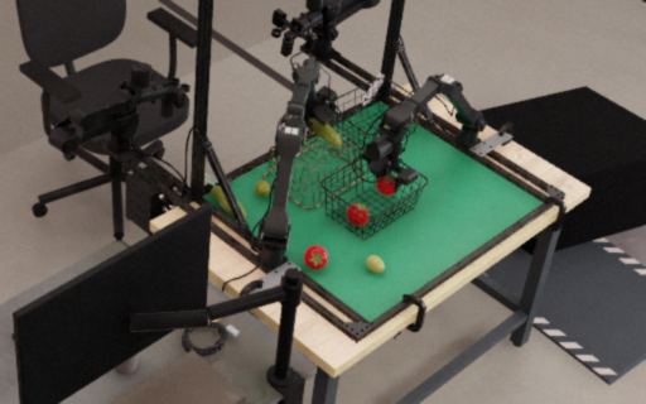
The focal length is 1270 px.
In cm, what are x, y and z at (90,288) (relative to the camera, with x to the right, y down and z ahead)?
(-50.5, 18.7, 275.3)

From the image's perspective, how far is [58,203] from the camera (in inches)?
196.19

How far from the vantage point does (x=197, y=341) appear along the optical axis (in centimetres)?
325.8

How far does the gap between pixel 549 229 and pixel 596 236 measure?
42.37 inches

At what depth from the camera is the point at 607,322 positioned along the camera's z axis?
15.622 feet

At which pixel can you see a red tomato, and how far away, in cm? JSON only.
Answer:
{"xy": [318, 261], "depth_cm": 369.1}

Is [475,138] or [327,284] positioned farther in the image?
[475,138]

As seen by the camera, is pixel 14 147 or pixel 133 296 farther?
pixel 14 147

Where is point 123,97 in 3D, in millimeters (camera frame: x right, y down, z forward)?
(-616, -321, 3911)

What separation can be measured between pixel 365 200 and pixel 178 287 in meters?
1.114

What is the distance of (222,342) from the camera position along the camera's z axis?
3.239 metres

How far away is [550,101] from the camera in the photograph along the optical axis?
16.979ft

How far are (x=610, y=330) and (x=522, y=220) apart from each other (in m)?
0.963

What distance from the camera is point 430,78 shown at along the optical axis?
3868 mm

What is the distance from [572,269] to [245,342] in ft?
6.792

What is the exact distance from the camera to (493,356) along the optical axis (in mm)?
4581

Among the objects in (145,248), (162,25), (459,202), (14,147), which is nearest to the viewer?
(145,248)

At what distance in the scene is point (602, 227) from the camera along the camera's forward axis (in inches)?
200.46
